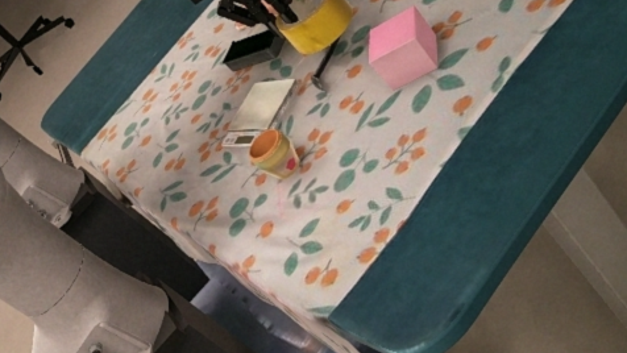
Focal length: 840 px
Input: In this picture, how far from the camera is the small silver digital scale near (258, 107) in m? Format: JSON
Output: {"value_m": 1.28}
Input: distance camera the pink block near (406, 33)
(Unit: m) Format: JSON
Output: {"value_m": 1.07}
Input: i need the depth for the small cup near (281, 156)
(Unit: m) Format: JSON
Output: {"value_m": 1.12}
